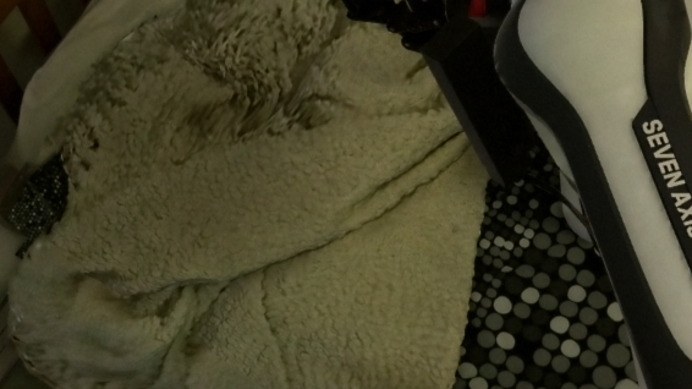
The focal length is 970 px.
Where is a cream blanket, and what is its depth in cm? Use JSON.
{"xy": [263, 154], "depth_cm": 118.1}
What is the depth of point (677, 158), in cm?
43.3
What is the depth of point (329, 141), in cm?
116.7
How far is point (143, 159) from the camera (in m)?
1.223
